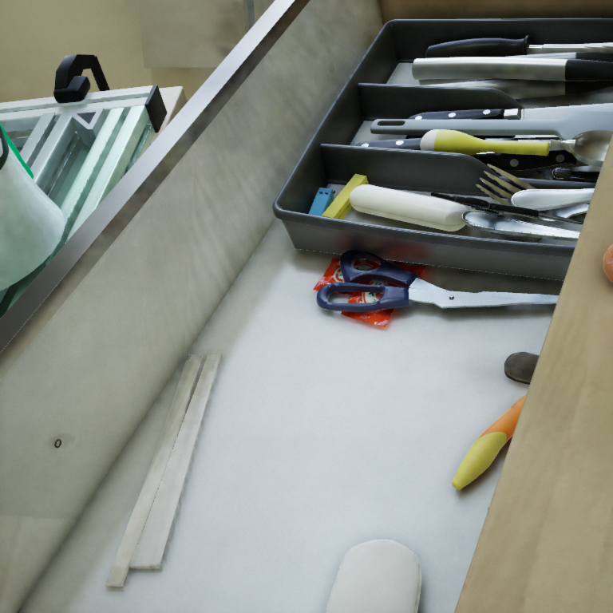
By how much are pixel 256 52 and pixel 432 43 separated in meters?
0.272

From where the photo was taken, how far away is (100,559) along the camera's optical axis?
0.594m

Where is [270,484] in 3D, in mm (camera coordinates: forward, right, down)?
(610, -25, 124)

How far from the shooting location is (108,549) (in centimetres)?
59.8

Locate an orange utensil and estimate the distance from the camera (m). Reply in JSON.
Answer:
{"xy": [493, 435], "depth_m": 0.587}

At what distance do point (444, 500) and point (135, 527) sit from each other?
213 mm

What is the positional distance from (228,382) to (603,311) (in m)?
0.347

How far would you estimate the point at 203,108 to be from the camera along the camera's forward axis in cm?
68.7

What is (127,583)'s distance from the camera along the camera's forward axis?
576mm

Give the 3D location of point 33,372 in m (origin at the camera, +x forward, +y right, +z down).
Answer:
(0.557, -0.175, 0.042)

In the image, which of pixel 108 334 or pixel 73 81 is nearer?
pixel 108 334

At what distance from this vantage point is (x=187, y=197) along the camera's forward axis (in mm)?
684

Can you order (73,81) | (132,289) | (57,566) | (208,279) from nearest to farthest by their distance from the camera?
(57,566) → (132,289) → (208,279) → (73,81)

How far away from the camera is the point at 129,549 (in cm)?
59.1

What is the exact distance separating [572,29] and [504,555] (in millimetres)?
687

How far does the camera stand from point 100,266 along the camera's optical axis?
0.602m

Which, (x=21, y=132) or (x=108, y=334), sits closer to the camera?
(x=108, y=334)

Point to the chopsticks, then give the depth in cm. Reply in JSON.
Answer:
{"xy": [178, 460], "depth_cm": 63.5}

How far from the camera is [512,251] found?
2.178ft

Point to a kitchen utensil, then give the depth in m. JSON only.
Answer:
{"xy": [451, 69], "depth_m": 0.876}

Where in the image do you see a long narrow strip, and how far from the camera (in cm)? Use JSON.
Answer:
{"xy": [160, 464], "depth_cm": 63.7}
